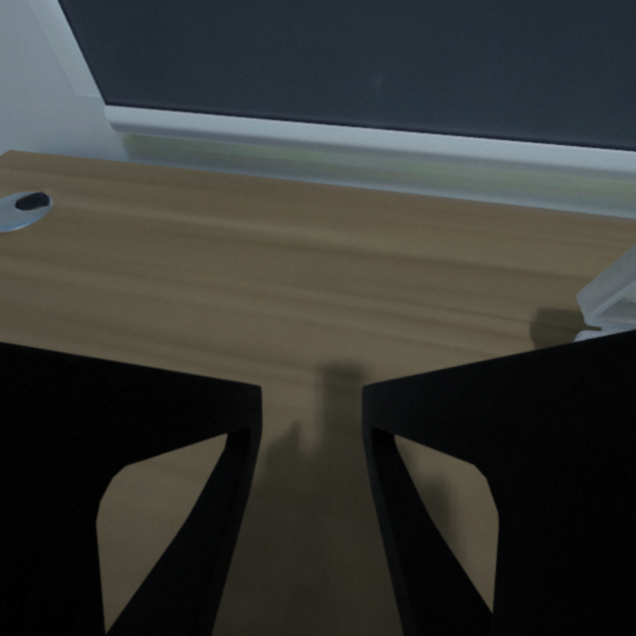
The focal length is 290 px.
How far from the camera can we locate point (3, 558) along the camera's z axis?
0.71 inches

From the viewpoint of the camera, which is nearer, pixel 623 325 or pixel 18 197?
pixel 623 325

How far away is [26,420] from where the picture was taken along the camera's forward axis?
0.019 m

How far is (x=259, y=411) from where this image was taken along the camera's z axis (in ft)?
0.270

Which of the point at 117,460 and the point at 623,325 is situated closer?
the point at 117,460

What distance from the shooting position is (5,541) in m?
0.018

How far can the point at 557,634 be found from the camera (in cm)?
1.9

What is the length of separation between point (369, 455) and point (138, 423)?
5.9 centimetres

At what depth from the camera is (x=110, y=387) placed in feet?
0.087

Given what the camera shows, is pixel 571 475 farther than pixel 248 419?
No

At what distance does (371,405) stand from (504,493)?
0.154 ft

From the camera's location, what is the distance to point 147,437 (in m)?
0.032

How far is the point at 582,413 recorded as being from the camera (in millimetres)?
18

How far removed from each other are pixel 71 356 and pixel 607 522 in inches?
1.44

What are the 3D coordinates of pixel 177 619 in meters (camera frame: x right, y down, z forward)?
(-0.021, 0.045, 0.043)

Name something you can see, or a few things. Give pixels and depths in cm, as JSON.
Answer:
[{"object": "grey disc", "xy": [18, 206], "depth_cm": 28.3}]

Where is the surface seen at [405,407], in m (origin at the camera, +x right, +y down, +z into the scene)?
(0.014, 0.014, 0.047)
